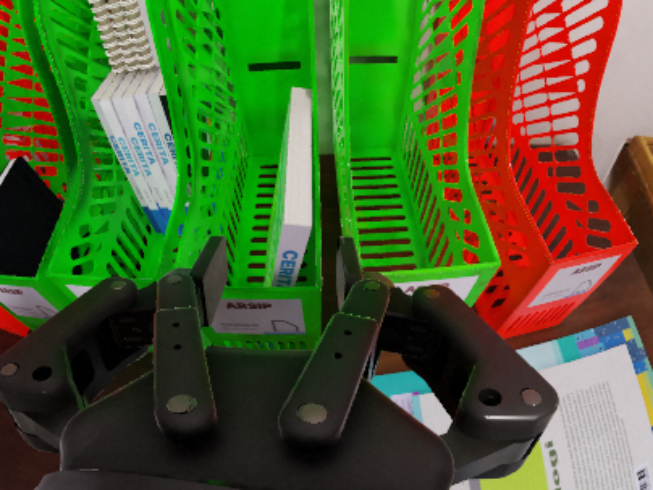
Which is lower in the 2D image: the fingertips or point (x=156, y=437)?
point (x=156, y=437)

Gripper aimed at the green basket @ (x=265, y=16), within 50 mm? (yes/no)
no

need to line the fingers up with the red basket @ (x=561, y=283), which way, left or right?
right

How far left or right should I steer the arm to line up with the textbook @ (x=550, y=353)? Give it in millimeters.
right 216 mm

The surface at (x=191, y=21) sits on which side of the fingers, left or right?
left

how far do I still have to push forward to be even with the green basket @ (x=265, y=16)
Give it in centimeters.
20.4 cm

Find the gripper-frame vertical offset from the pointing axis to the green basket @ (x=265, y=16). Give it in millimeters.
up 129 mm

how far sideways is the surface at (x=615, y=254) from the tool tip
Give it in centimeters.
right 21.6 cm

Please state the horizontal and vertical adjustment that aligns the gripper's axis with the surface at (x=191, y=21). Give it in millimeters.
left 66 mm; up 114 mm

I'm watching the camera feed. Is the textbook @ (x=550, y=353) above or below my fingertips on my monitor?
below

